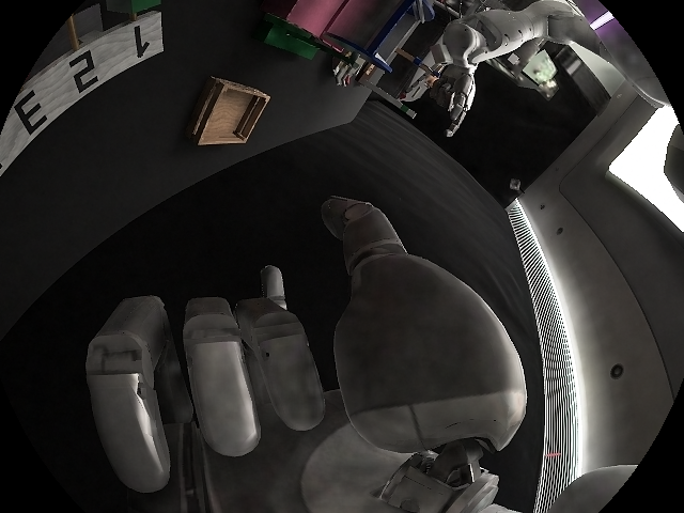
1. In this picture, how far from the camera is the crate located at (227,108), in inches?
Estimated at 11.8 in.
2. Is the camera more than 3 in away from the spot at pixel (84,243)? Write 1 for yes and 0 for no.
1
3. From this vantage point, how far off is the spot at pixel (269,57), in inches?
11.3 in or so.
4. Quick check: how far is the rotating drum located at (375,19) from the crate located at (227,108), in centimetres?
Just about 24.0 cm.
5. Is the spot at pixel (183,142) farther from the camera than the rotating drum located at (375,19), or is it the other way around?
The spot at pixel (183,142), by depth.
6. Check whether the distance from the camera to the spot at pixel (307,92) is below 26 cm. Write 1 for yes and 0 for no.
0
